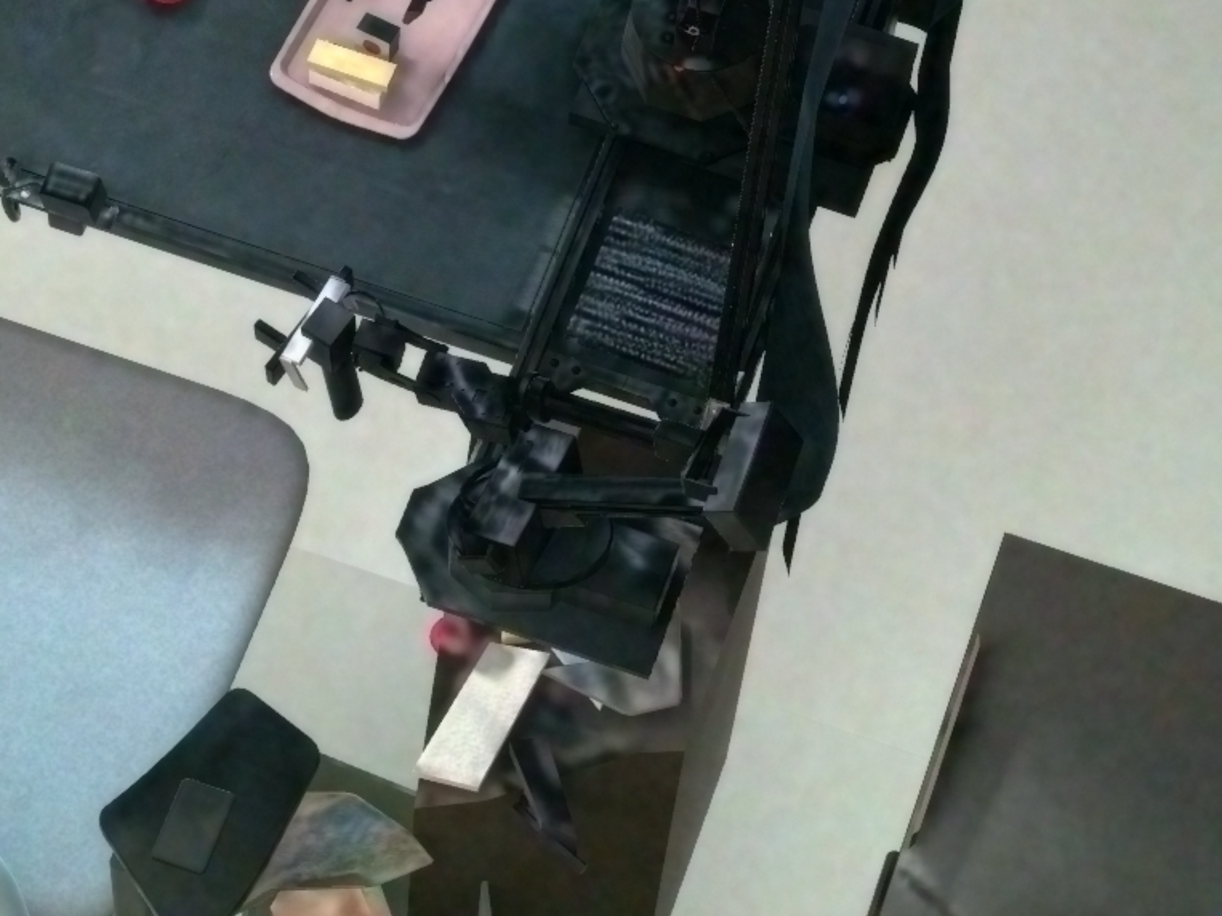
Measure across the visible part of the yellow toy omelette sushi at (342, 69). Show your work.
Real size ≈ 7.8 cm
Edge pixels: (309, 56), (390, 88)
Size in the image = √((390 − 309)² + (88 − 56)²) = 87 px
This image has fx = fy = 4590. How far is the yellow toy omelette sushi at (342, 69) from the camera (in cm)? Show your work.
Depth = focal length × real size / size in the image = 4590 × 7.8 / 87 = 411.5 cm
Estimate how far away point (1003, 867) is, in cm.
352.4
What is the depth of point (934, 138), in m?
4.160
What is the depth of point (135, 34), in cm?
413.2
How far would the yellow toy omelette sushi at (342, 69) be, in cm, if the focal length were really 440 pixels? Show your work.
Depth = focal length × real size / size in the image = 440 × 7.8 / 87 = 39.4 cm
